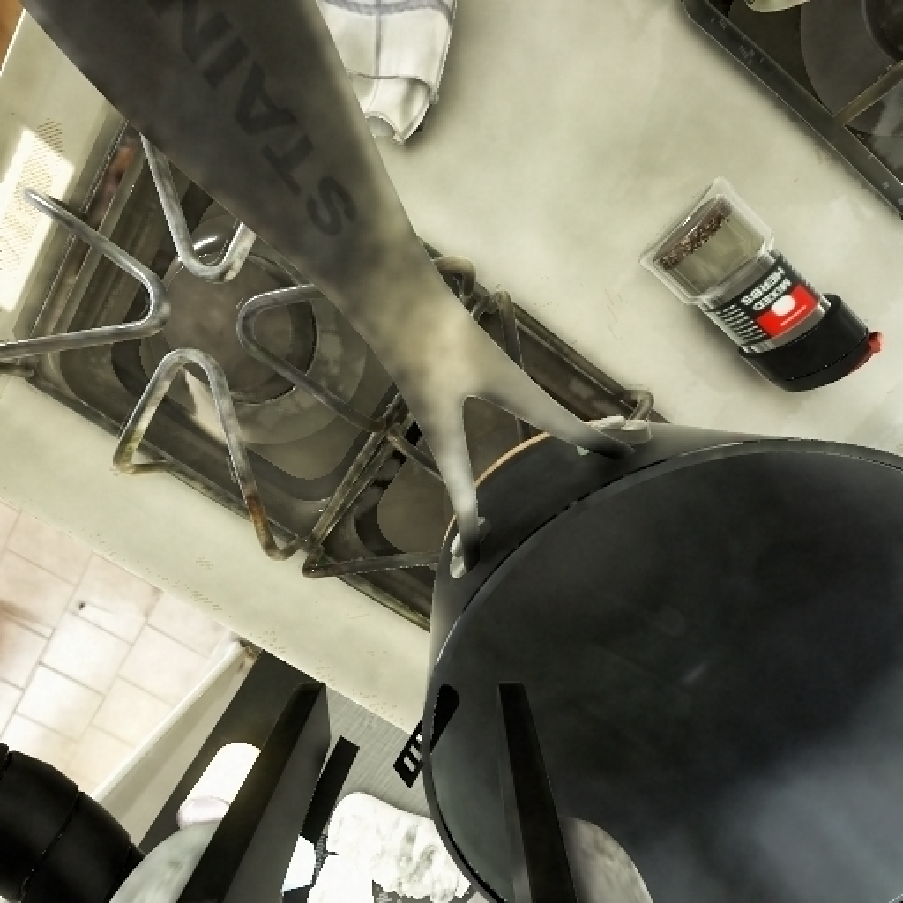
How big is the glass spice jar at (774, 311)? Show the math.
True size ≈ 12.1 cm
Endpoints: (675, 213), (843, 379)
Size in pixels = √((843 - 675)² + (379 - 213)²) = 236 px
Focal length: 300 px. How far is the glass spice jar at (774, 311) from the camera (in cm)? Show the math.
Distance = focal length · true size / size in pixels = 300 · 12.1 / 236 = 15.4 cm
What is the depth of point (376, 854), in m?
0.434
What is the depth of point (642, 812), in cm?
12.4
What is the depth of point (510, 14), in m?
0.159
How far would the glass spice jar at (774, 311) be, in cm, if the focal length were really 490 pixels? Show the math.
Distance = focal length · true size / size in pixels = 490 · 12.1 / 236 = 25.1 cm
